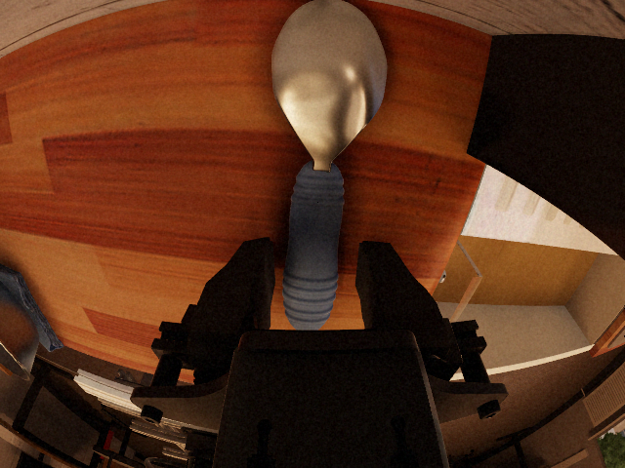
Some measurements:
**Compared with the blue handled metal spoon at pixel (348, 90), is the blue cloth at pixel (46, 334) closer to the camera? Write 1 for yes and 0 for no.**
0

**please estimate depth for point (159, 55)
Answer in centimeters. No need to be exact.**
Approximately 7 cm

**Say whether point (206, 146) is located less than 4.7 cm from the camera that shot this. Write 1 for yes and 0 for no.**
0

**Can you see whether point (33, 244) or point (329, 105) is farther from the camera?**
Point (33, 244)

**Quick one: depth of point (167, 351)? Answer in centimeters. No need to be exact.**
Approximately 7 cm

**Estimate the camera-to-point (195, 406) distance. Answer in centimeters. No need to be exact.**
Approximately 5 cm

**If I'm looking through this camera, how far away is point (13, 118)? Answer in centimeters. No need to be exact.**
Approximately 8 cm

